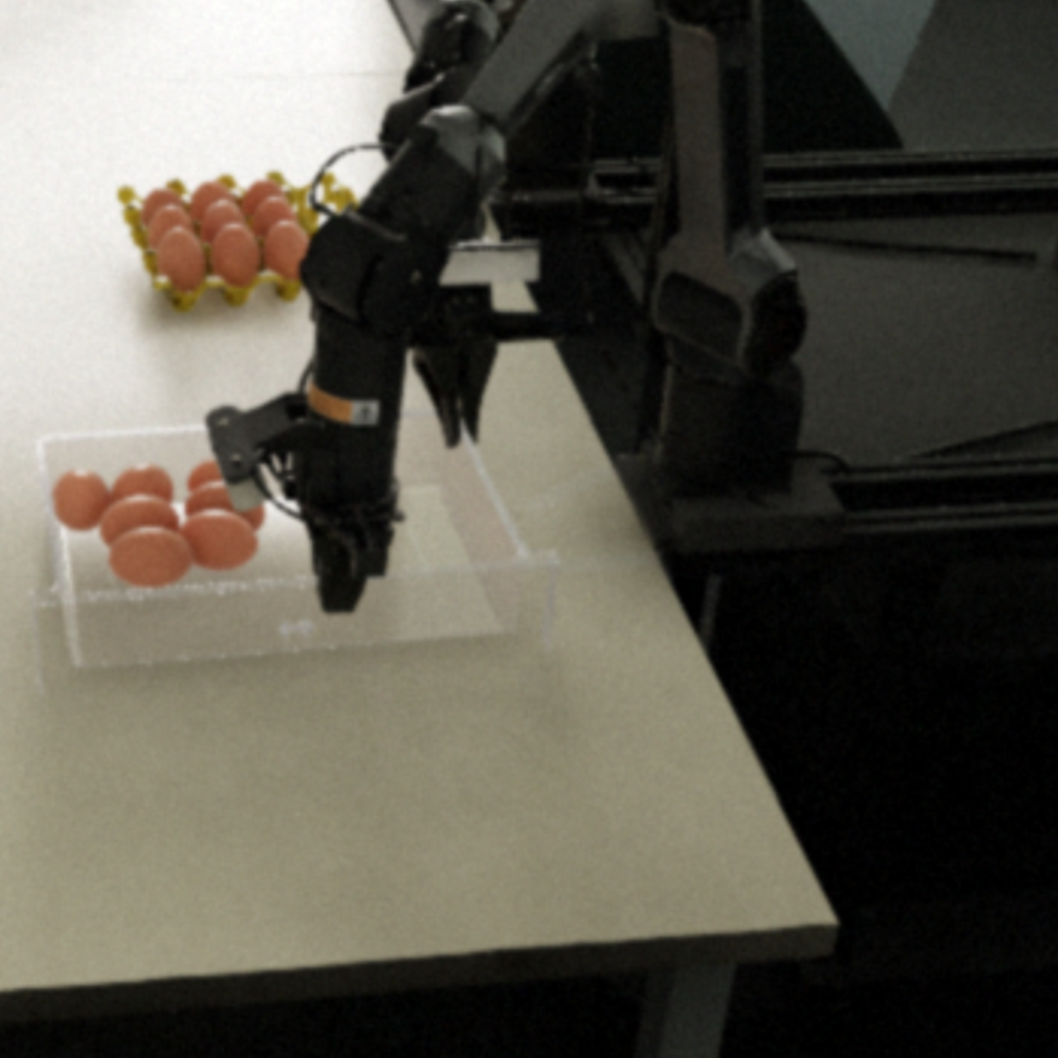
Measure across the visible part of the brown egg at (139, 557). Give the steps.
Actual span ≈ 5.8 cm
Endpoints: (109, 557), (194, 557)
Span in the image = 194 - 109 = 85 px
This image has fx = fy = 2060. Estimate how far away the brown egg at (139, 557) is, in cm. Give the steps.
Distance = focal length · actual span / span in the image = 2060 · 5.8 / 85 = 140.6 cm
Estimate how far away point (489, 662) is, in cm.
139.0
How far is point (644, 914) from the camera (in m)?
1.19
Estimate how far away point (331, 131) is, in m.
2.13
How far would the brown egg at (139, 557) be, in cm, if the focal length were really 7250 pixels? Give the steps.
Distance = focal length · actual span / span in the image = 7250 · 5.8 / 85 = 494.7 cm
